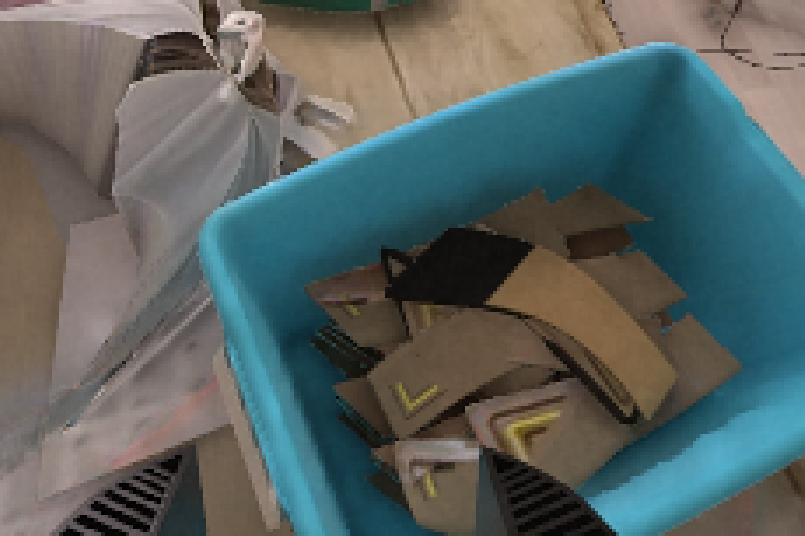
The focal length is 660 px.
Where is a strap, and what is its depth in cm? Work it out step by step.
Position in the image: (526, 415)
Opposite edges: (523, 392), (541, 458)
Size in the image = √((541 − 523)² + (458 − 392)²) = 68 px
True size ≈ 3.6 cm
Distance from the camera = focal length × true size ÷ size in the image = 660 × 3.6 ÷ 68 = 34.9 cm
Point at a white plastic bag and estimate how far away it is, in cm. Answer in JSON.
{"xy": [159, 117], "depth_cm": 41.4}
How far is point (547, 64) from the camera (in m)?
0.602
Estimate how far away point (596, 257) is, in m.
0.411
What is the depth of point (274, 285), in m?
0.415
